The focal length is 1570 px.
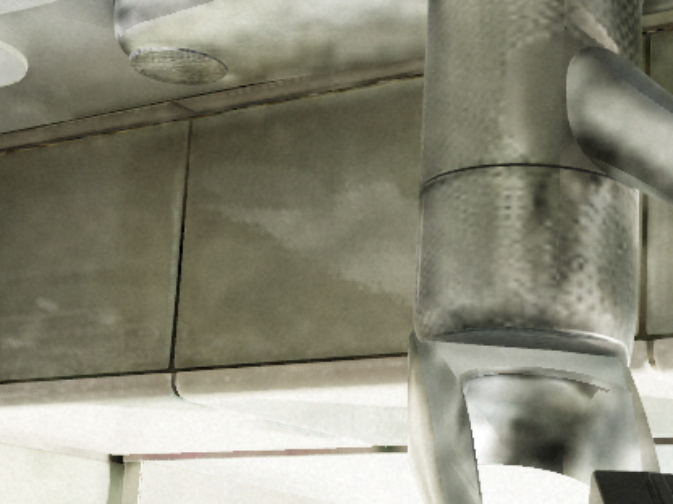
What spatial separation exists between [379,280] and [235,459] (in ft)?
0.623

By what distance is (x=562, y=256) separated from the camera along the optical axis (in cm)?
31.1

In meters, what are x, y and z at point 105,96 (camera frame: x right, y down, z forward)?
(-0.070, -0.047, 0.481)

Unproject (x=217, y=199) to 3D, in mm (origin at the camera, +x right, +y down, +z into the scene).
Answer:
(-36, -16, 479)

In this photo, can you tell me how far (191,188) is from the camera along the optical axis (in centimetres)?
48.7

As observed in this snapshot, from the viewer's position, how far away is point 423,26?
1.229 ft

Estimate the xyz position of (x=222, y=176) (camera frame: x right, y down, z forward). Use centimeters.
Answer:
(-3.4, -2.3, 48.0)

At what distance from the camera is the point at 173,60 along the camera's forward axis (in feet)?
1.331

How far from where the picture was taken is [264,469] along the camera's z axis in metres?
0.632

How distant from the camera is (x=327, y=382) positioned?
1.444 feet

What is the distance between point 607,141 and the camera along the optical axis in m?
0.311

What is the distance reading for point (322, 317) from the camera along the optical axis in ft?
1.460

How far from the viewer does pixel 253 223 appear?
468 millimetres
